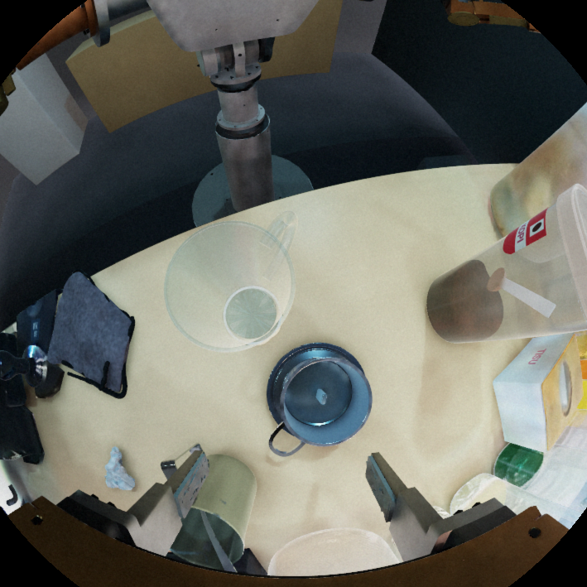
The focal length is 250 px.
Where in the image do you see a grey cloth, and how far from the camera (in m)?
(79, 347), 0.211 m

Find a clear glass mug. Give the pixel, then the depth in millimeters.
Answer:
[217, 285], 188 millimeters

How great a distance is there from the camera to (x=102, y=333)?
0.22 meters

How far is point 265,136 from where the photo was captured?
608 millimetres

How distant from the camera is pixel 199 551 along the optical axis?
108 millimetres

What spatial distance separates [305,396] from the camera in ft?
0.69

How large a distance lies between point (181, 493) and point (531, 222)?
0.830ft

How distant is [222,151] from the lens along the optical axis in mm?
646

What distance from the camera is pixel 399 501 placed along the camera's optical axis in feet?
0.22

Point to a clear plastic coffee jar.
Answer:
(526, 259)

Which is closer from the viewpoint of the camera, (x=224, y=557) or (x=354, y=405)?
(x=224, y=557)

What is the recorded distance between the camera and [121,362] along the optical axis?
0.21 metres

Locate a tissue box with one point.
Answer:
(522, 385)

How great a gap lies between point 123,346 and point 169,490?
0.20 meters

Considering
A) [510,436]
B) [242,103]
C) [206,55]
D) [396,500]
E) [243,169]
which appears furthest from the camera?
[243,169]

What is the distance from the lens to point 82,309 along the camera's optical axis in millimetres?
222

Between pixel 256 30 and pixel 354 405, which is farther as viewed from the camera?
pixel 256 30

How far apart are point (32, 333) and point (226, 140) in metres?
0.63

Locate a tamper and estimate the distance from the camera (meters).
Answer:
[28, 367], 0.181 meters

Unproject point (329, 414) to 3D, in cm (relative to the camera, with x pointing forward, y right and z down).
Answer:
(20.9, 3.4, 11.1)

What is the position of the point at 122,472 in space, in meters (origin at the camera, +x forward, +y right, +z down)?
(0.178, -0.191, 0.198)

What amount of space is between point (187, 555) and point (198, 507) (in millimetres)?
64
